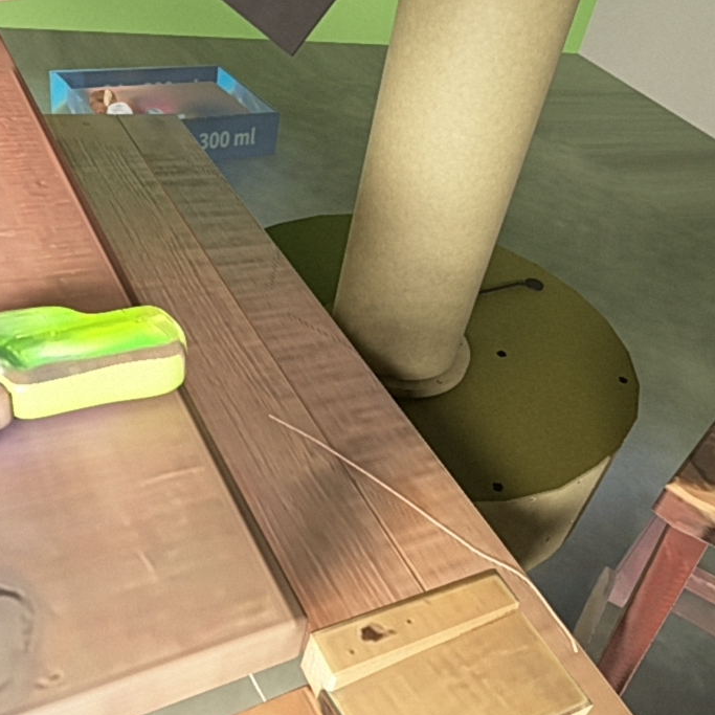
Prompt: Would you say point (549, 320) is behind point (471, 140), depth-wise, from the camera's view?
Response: Yes

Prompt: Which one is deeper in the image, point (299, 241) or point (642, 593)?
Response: point (299, 241)

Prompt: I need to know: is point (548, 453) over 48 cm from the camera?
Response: Yes

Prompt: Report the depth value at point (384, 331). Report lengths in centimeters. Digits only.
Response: 87

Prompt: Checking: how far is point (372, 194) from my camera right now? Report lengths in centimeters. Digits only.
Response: 81

